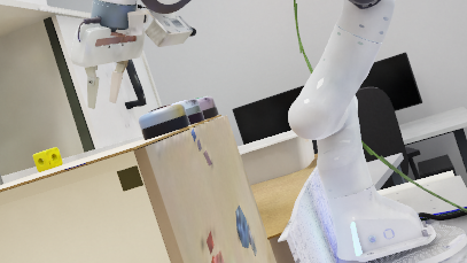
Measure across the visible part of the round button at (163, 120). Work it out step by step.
Physical span ≈ 6.8 cm
Endpoints: (141, 128), (186, 113)
Span in the image = √((186 − 141)² + (128 − 113)²) = 47 px
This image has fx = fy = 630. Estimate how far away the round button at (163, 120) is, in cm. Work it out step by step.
Depth = focal length × physical span / span in the image = 630 × 6.8 / 47 = 91.1 cm
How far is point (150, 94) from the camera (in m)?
2.105
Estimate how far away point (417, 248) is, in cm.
135.8
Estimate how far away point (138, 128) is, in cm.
192.3
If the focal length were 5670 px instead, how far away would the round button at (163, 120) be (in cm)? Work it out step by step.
Depth = focal length × physical span / span in the image = 5670 × 6.8 / 47 = 820.3 cm
